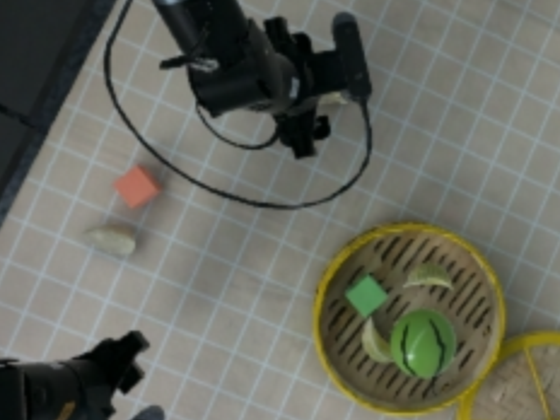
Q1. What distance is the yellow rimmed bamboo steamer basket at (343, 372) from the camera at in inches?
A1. 33.4 in.

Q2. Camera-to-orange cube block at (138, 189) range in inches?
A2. 33.4 in.

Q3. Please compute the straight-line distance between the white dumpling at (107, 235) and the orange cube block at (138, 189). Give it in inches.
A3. 2.6 in.

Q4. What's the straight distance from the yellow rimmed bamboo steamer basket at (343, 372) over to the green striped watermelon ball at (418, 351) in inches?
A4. 4.5 in.

